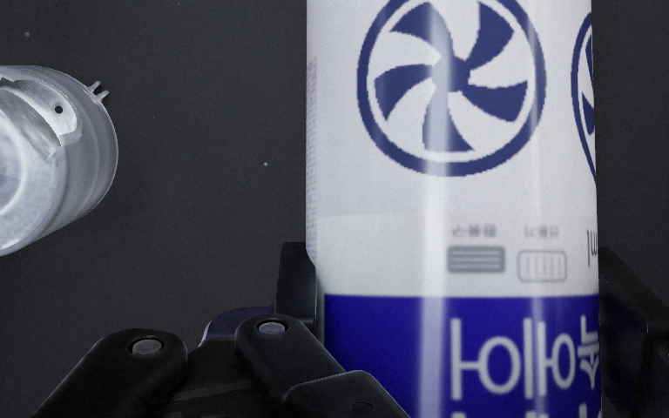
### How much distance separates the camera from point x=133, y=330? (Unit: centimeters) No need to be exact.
12 centimeters

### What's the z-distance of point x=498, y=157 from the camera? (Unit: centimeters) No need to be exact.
13 centimeters

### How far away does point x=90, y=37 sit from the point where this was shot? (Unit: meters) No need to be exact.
0.26 meters

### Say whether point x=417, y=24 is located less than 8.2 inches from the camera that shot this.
yes

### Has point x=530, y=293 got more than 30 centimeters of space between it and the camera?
no

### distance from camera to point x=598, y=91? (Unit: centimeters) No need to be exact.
27 centimeters

